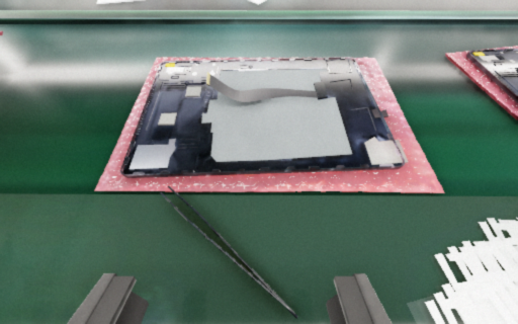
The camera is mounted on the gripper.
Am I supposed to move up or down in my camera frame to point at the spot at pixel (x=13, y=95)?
up
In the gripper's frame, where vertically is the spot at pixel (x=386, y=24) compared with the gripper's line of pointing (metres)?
0.10 metres up
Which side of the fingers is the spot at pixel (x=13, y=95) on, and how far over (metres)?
0.28 metres left
